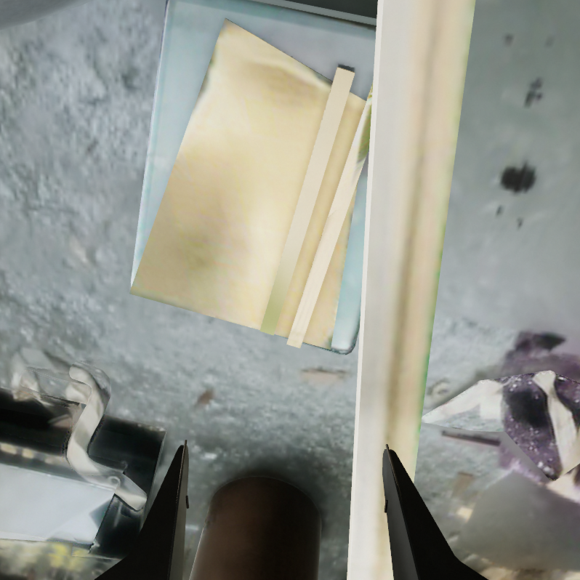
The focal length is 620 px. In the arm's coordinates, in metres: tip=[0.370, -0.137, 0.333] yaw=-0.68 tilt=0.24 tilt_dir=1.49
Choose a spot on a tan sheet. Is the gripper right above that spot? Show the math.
Tan sheet: at (256, 169)
Where the gripper would land: (333, 96)
Error right in the picture ≈ -0.063 m
Error up in the picture ≈ -0.064 m
Picture right, in the arm's axes = (cos(yaw), sin(yaw)) = (cos(-0.68), sin(-0.68)) = (0.778, -0.629)
Picture up, in the arm's axes = (-sin(yaw), cos(yaw)) = (0.629, 0.778)
Move = error right · picture right + error up · picture up = -0.063 · (0.778, -0.629) + (-0.064) · (0.629, 0.778) = (-0.089, -0.010) m
Goal = tip + move = (0.370, -0.137) + (-0.089, -0.010) = (0.281, -0.147) m
Length of the move = √((-0.089)² + (-0.010)²) = 0.090 m
Lined up (within 0.02 m)? 0.090 ≥ 0.02, so no
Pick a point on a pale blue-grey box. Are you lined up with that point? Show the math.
Pale blue-grey box: at (331, 32)
Where the gripper would land: (333, 96)
Error right in the picture ≈ -0.004 m
Error up in the picture ≈ 0.045 m
Picture right, in the arm's axes = (cos(yaw), sin(yaw)) = (cos(-0.68), sin(-0.68)) = (0.778, -0.629)
Picture up, in the arm's axes = (-sin(yaw), cos(yaw)) = (0.629, 0.778)
Move = error right · picture right + error up · picture up = -0.004 · (0.778, -0.629) + 0.045 · (0.629, 0.778) = (0.025, 0.038) m
Goal = tip + move = (0.370, -0.137) + (0.025, 0.038) = (0.395, -0.099) m
Length of the move = √(0.025² + 0.038²) = 0.045 m
Lined up (within 0.02 m)? 0.045 ≥ 0.02, so no
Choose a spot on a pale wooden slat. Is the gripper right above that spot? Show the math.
Pale wooden slat: at (434, 22)
Where the gripper would land: (333, 96)
Error right in the picture ≈ 0.021 m
Error up in the picture ≈ 0.081 m
Picture right, in the arm's axes = (cos(yaw), sin(yaw)) = (cos(-0.68), sin(-0.68)) = (0.778, -0.629)
Picture up, in the arm's axes = (-sin(yaw), cos(yaw)) = (0.629, 0.778)
Move = error right · picture right + error up · picture up = 0.021 · (0.778, -0.629) + 0.081 · (0.629, 0.778) = (0.067, 0.050) m
Goal = tip + move = (0.370, -0.137) + (0.067, 0.050) = (0.437, -0.087) m
Length of the move = √(0.067² + 0.050²) = 0.084 m
Lined up (within 0.02 m)? 0.084 ≥ 0.02, so no
